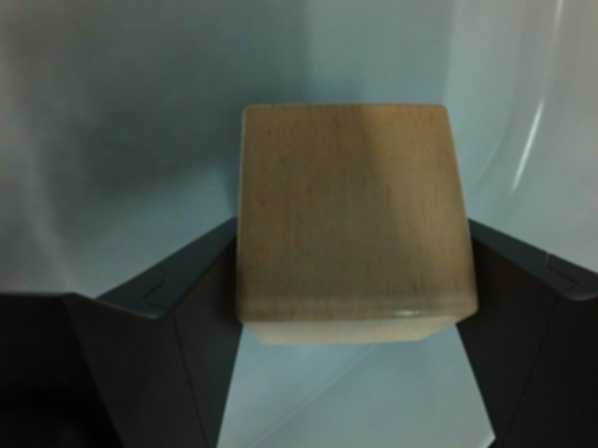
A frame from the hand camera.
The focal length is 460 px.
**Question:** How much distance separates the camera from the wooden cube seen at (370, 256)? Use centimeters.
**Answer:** Its depth is about 8.2 cm.

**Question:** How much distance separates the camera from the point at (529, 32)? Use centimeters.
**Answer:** Its depth is about 22.9 cm.

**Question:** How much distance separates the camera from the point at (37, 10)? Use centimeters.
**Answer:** Its depth is about 7.7 cm.

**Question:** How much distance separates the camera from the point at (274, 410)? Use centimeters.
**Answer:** Its depth is about 21.4 cm.

